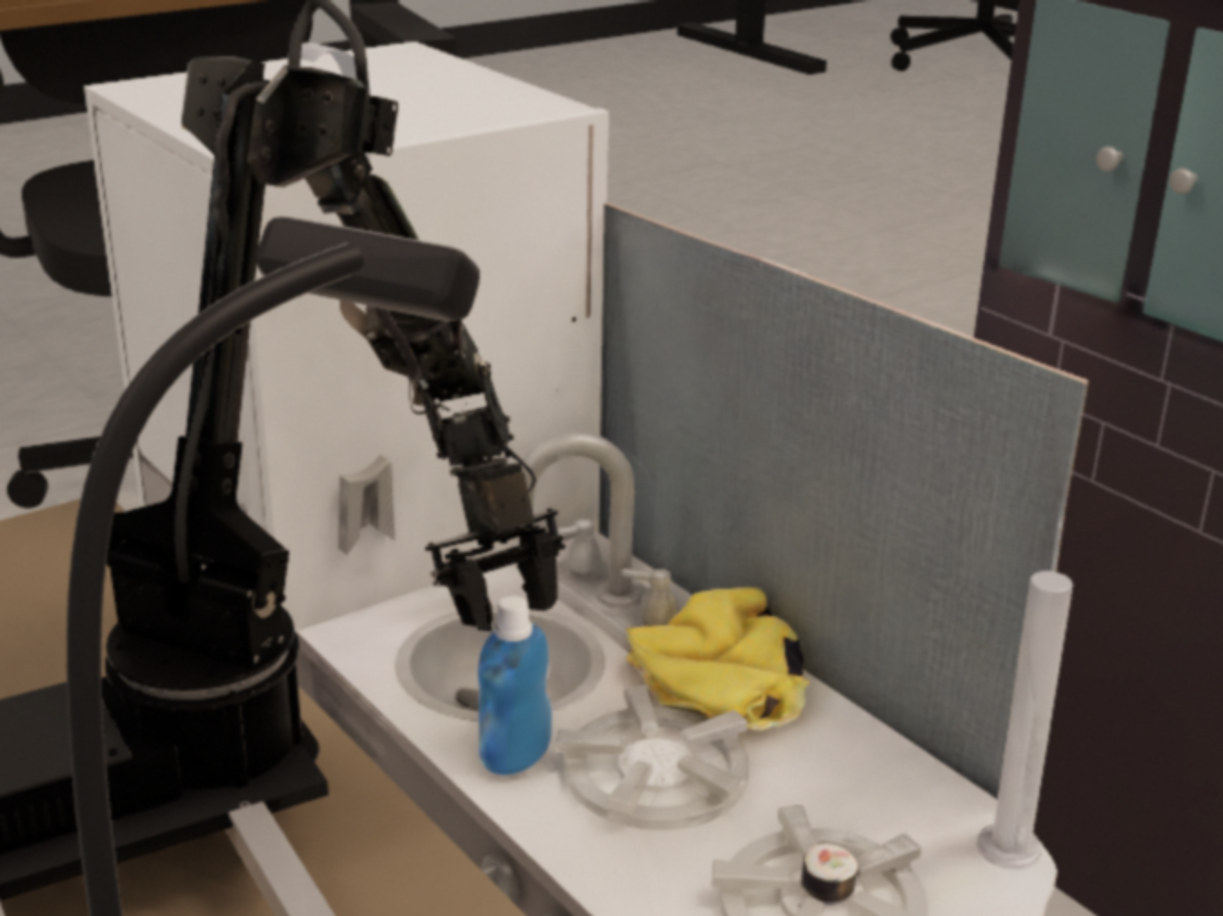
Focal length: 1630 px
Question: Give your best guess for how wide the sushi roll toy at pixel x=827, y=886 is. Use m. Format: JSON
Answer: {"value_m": 0.03}

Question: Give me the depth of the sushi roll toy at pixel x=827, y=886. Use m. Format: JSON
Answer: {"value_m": 1.00}

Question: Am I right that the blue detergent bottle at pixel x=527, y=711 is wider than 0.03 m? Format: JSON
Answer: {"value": true}

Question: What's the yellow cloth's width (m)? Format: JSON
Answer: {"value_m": 0.12}

